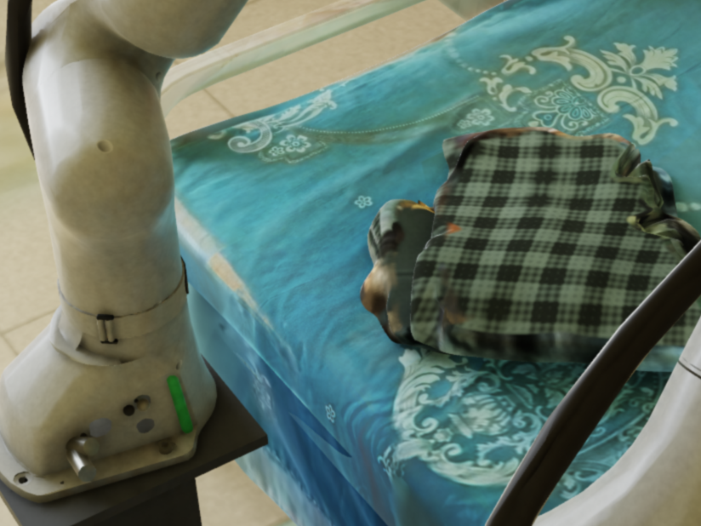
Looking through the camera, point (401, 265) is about 1.85 m away.
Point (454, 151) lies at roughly 1.99 m from the camera.
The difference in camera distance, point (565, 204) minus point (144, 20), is 0.44 m.
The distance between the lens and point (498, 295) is 1.76 m.
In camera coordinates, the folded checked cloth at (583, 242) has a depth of 1.82 m.
